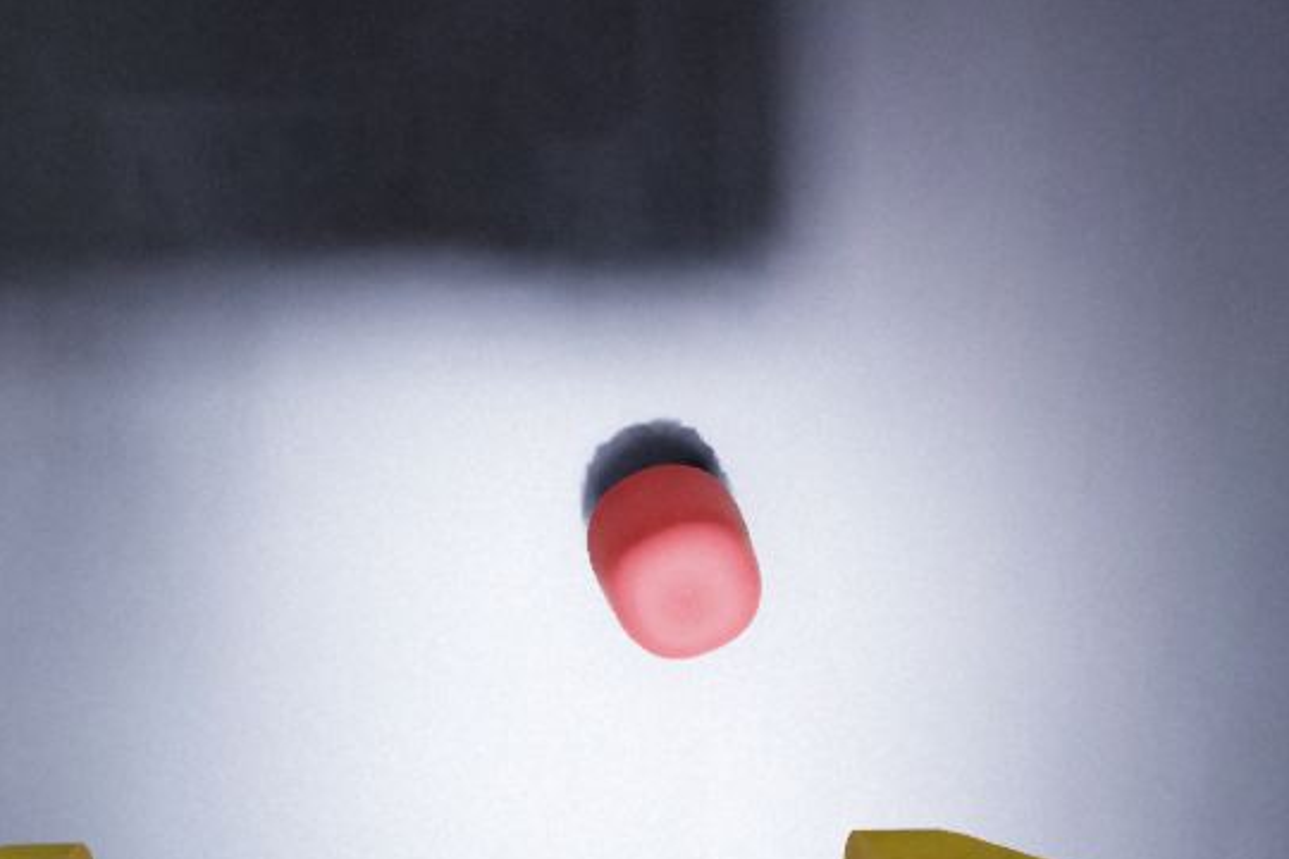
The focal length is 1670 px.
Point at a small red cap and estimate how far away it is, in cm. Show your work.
Position in the image: (648, 561)
Opposite edges: (633, 475), (720, 649)
Size in the image = sqrt((720 - 633)^2 + (649 - 475)^2) = 195 px
True size: about 1.9 cm
Distance from the camera = focal length * true size / size in the image = 1670 * 1.9 / 195 = 16.3 cm
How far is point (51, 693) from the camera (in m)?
0.170
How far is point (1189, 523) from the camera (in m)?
0.168
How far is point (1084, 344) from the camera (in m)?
0.165
